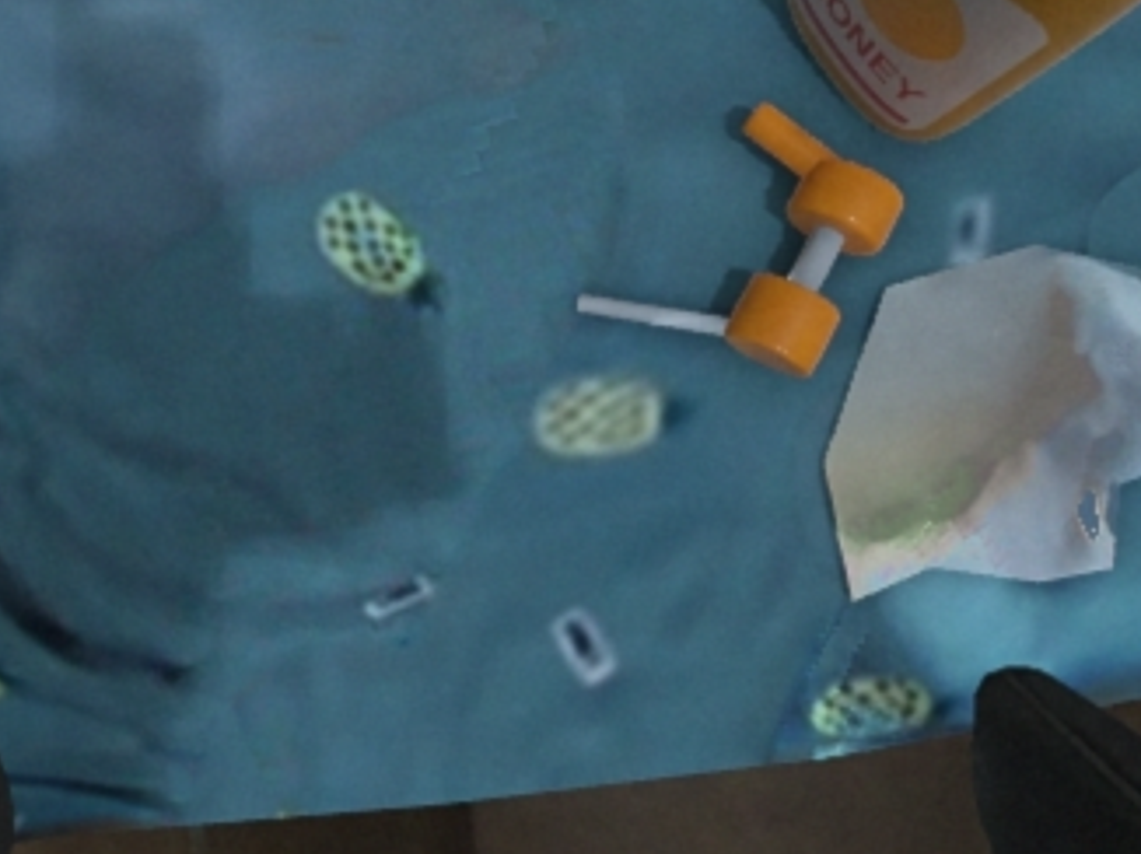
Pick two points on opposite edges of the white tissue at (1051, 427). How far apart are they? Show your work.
True size: about 10.5 cm
Endpoints: (1018, 249), (1078, 573)
Size in pixels = sqrt((1078 - 1018)^2 + (573 - 249)^2) = 330 px
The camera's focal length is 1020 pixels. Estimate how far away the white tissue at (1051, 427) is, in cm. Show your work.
Depth = focal length * true size / size in pixels = 1020 * 10.5 / 330 = 32.5 cm
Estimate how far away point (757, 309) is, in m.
0.32
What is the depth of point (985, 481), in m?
0.33
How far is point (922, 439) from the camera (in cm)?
33.4
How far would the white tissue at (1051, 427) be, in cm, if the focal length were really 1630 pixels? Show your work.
Depth = focal length * true size / size in pixels = 1630 * 10.5 / 330 = 51.9 cm
